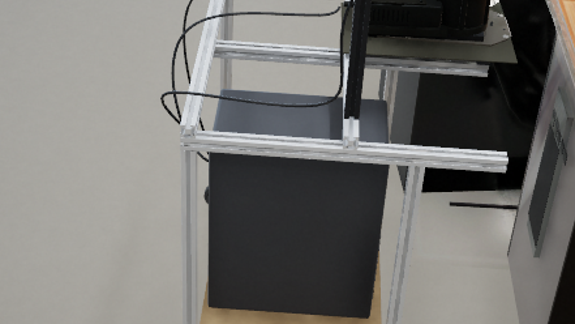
1. At what distance from the camera does the surface at (312, 124) appear, in m? Use a full sentence.
In this image, the depth of the surface at (312, 124) is roughly 1.52 meters.
2. How far into the scene is the surface at (394, 80), counting from the camera, in m? Use a full sentence.
The distance between the lens and the surface at (394, 80) is 1.92 meters.
3. Where along the depth axis is the surface at (266, 291), counting from the camera, in m? Use a full sentence.
In camera coordinates, the surface at (266, 291) has a depth of 1.61 meters.
4. need distance the surface at (291, 238) to the surface at (394, 80)
Report lengths in m. Use a full sentence.
In the real scene, the surface at (291, 238) and the surface at (394, 80) are separated by 0.49 meters, point to point.
5. Tell me the distance from the camera to the surface at (264, 191). Report lengths in m. Use a full sentence.
Judging by eye, the surface at (264, 191) is 1.50 meters from the camera.
6. Please tell me whether the surface at (428, 182) or the surface at (291, 238) is farther from the camera. Use a full sentence.
Between the surface at (428, 182) and the surface at (291, 238), the more distant from the lens is the surface at (428, 182).
